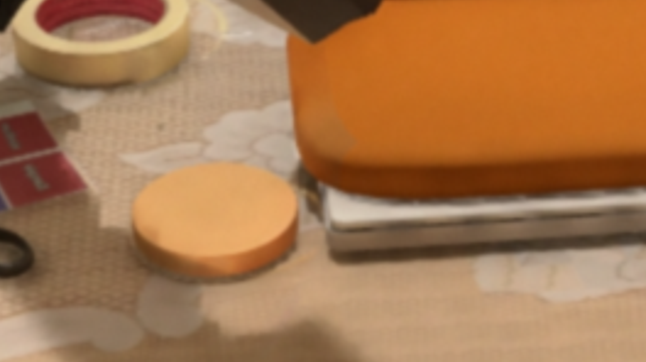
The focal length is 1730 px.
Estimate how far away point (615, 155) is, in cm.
91.9
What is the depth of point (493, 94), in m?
0.952
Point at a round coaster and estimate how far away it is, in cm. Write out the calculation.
Pixel: (211, 214)
Edge pixels: (132, 218), (297, 218)
Span in the image = 297 - 132 = 165 px
Real span ≈ 8.7 cm
Distance = focal length · real span / span in the image = 1730 · 8.7 / 165 = 91.2 cm
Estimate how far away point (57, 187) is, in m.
0.960
